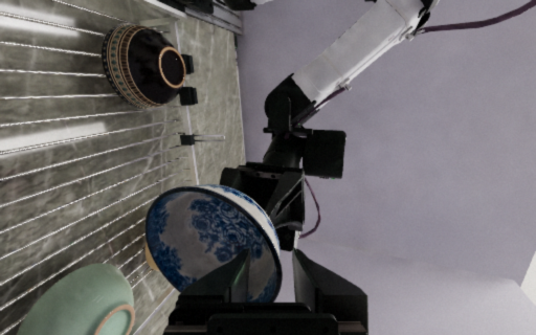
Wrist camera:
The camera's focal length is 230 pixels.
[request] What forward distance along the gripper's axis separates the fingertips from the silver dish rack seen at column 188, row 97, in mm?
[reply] Around 198 mm
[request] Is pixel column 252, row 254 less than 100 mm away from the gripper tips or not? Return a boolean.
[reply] True
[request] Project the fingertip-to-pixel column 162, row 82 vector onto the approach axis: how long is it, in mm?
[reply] Around 113 mm
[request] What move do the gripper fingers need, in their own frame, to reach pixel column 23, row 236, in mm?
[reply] Left by 281 mm, then up by 9 mm, then forward by 83 mm
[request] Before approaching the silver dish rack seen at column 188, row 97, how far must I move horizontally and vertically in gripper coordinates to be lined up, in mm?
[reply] Left by 137 mm, then up by 215 mm
